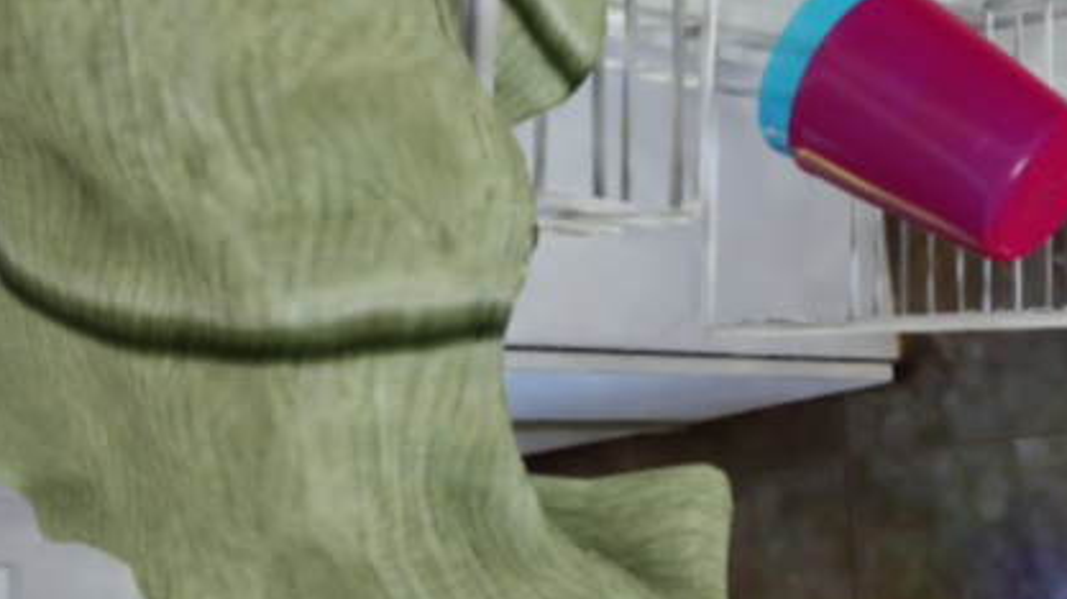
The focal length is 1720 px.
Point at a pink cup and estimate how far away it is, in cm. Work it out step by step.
Position in the image: (953, 165)
Opposite edges: (899, 217), (988, 38)
Span in the image = sqrt((988 - 899)^2 + (217 - 38)^2) = 200 px
Actual span ≈ 6.7 cm
Depth = focal length * actual span / span in the image = 1720 * 6.7 / 200 = 57.6 cm
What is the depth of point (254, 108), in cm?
20.8
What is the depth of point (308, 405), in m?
0.211
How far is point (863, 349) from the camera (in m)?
1.618
